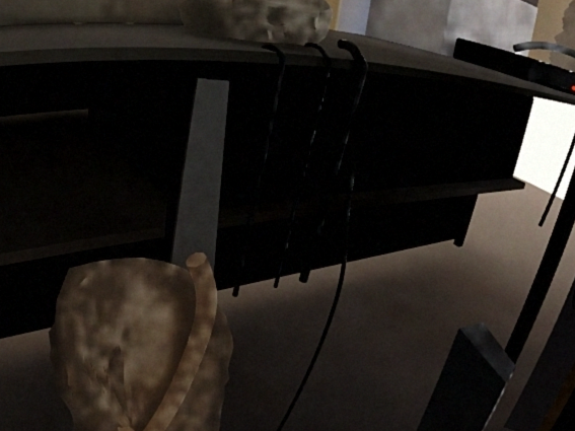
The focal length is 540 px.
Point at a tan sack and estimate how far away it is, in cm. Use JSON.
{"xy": [130, 416], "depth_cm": 33.3}
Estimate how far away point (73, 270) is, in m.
0.312
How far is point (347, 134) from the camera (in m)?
0.416
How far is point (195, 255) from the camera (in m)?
0.292
